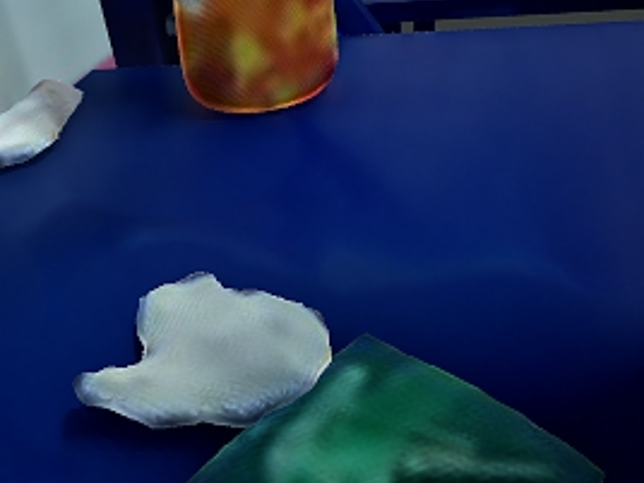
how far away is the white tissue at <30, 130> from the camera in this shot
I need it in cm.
Its depth is about 27 centimetres.
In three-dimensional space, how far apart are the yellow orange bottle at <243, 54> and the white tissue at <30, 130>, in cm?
Around 8 centimetres, point to point.
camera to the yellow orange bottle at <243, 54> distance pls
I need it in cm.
Estimated at 27 centimetres.
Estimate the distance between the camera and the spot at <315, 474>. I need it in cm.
Close to 13 centimetres.
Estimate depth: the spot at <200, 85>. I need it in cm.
It's 28 centimetres away.
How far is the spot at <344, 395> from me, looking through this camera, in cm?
14 centimetres from the camera.
